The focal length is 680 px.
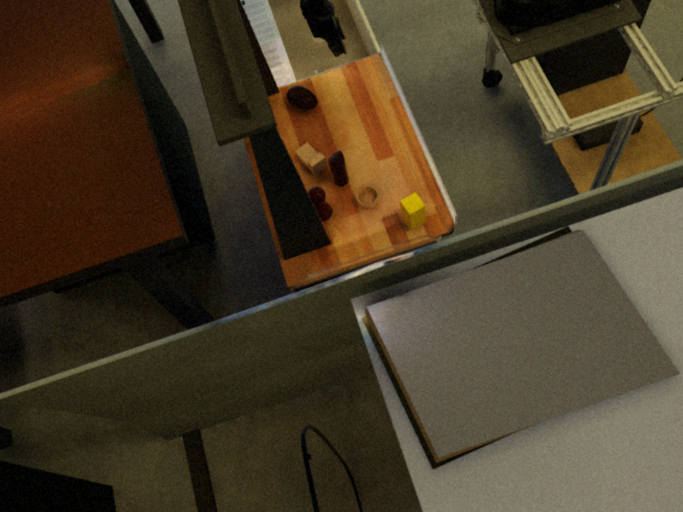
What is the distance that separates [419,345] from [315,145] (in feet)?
1.620

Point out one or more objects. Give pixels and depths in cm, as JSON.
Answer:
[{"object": "yellow block", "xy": [409, 213], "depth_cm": 107.4}, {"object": "light wooden block", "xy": [320, 164], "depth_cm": 117.6}, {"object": "dark brown egg-shaped block", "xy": [303, 95], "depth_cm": 122.0}, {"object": "laptop", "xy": [539, 304], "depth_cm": 86.7}]

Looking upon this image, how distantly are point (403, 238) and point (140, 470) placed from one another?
892 millimetres

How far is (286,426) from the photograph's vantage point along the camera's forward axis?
1562 mm

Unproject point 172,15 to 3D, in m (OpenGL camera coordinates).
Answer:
(-0.531, 0.753, -2.128)

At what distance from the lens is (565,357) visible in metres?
0.836

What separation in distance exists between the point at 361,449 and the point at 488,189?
0.722 meters

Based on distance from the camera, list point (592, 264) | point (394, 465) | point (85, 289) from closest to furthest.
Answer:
point (592, 264)
point (394, 465)
point (85, 289)

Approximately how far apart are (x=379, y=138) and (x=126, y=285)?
0.886 meters

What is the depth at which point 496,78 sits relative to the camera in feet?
6.013

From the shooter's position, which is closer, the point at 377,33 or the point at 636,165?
the point at 636,165

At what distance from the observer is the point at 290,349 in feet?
4.007

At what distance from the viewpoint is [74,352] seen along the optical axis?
170.4 centimetres

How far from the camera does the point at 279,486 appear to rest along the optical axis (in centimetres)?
150.9

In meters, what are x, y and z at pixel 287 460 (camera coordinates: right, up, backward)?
(-0.122, -0.464, -1.530)

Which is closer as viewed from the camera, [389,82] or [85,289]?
[389,82]

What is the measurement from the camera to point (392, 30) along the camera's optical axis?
1990mm

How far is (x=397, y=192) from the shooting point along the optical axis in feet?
3.805
